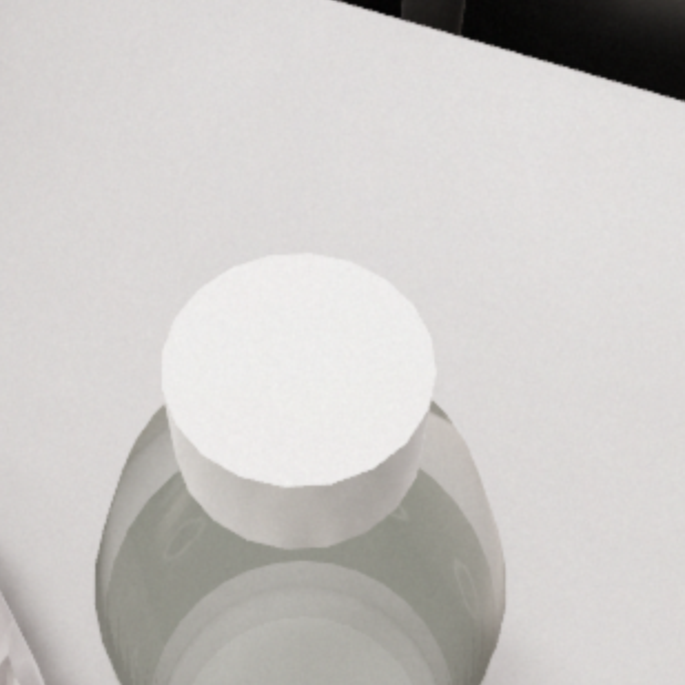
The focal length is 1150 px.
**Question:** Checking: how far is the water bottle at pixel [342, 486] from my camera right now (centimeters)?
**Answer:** around 11.9 centimeters

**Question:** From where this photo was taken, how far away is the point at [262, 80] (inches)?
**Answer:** around 14.6 inches

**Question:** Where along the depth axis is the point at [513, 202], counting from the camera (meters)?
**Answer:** around 0.344 meters

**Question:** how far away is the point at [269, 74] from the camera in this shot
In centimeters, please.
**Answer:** around 37.1 centimeters

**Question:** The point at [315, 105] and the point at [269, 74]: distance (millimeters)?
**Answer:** around 21 millimeters

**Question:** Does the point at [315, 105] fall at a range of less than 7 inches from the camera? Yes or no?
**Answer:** no

